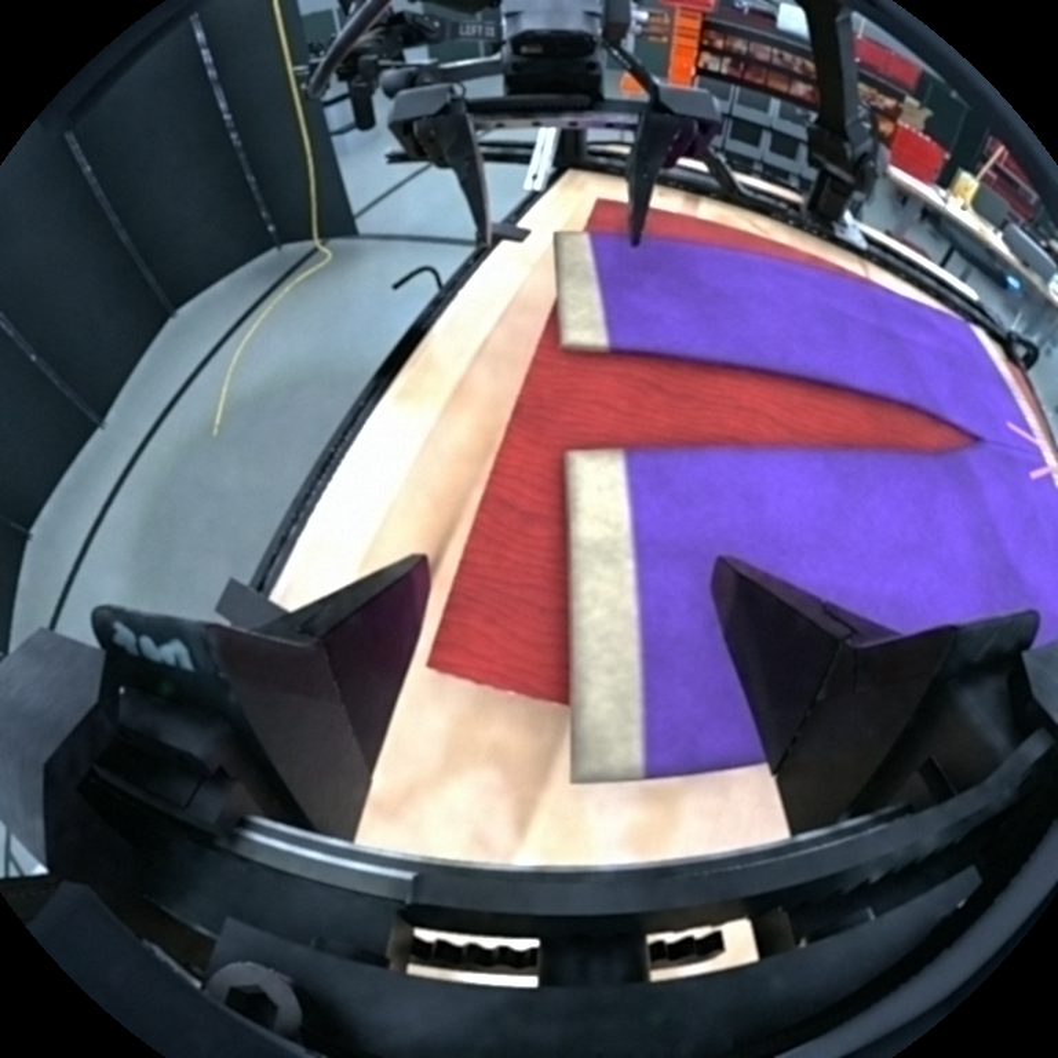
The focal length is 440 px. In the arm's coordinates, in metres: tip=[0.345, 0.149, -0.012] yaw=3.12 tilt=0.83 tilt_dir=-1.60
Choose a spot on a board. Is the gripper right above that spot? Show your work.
Board: pixel (513, 627)
Where the gripper would land: (561, 615)
Error right in the picture ~ -0.016 m
Error up in the picture ~ -0.004 m
Picture right, in the arm's axes = (cos(yaw), sin(yaw)) = (cos(3.12), sin(3.12)) = (-1.000, 0.022)
Picture up, in the arm's axes = (-sin(yaw), cos(yaw)) = (-0.022, -1.000)
Move = error right * picture right + error up * picture up = -0.016 * (-1.000, 0.022) + (-0.004) * (-0.022, -1.000) = (0.016, 0.004) m
Goal = tip + move = (0.345, 0.149) + (0.016, 0.004) = (0.361, 0.153) m
Distance to move = sqrt(0.016**2 + 0.004**2) = 0.016 m
Lined up (within 0.02 m)? 0.016 < 0.02, so yes
